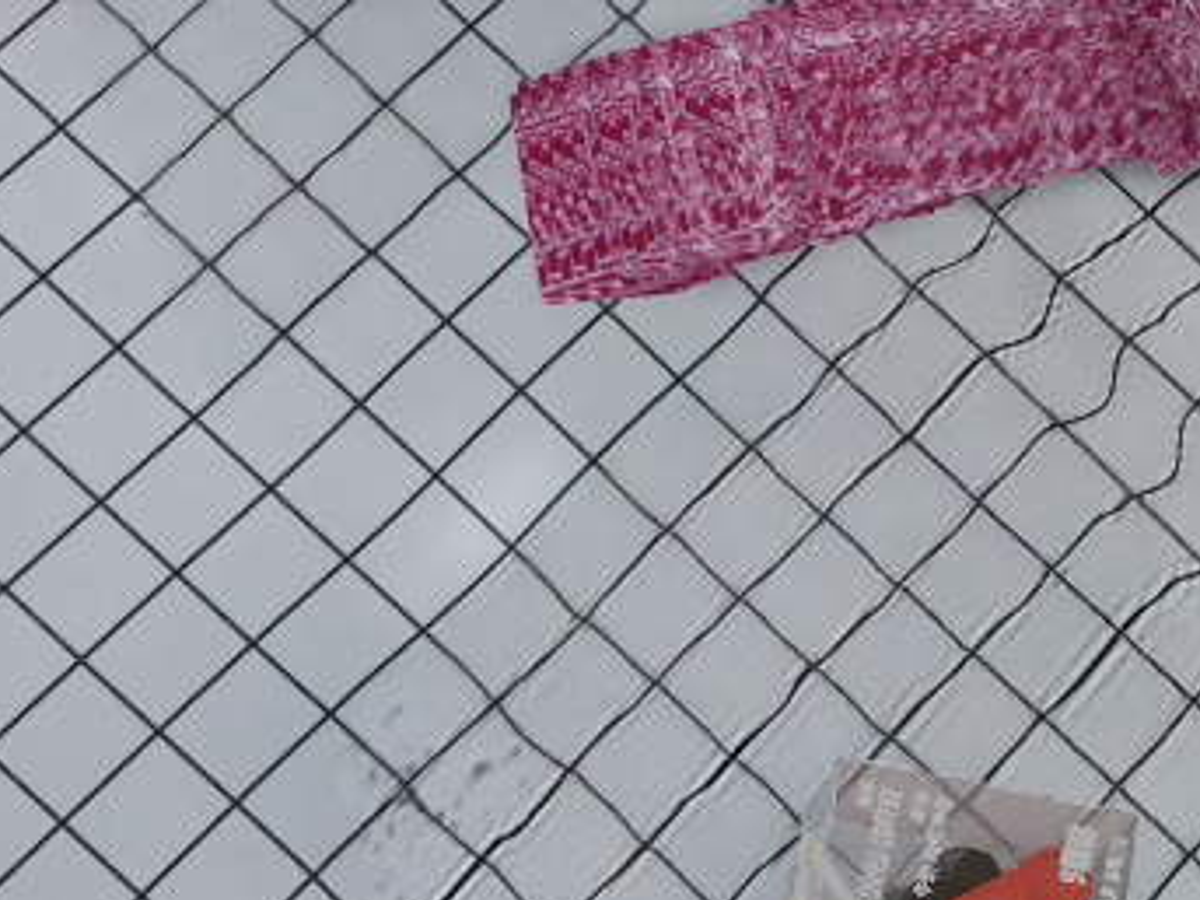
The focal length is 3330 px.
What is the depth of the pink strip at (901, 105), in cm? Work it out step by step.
Physical span ≈ 26.4 cm
Edge pixels: (525, 198), (1154, 43)
Apparent span = √((1154 − 525)² + (198 − 43)²) = 648 px
Depth = focal length × physical span / apparent span = 3330 × 26.4 / 648 = 135.7 cm
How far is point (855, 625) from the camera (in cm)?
127.1
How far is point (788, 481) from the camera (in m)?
1.28
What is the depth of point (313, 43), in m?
1.28
